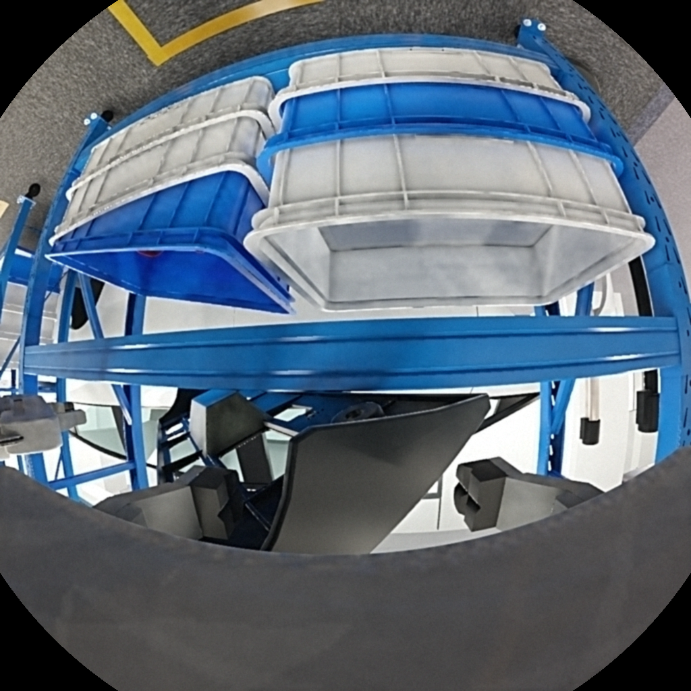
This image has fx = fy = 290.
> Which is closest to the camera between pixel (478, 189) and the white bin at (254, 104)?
pixel (478, 189)
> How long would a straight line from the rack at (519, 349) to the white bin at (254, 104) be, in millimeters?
480 millimeters
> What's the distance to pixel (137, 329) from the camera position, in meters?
0.725 meters
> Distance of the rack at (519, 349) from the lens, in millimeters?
207 millimeters
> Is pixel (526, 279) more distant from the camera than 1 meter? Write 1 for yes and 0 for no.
0
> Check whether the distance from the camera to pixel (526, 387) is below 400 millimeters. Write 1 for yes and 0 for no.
0
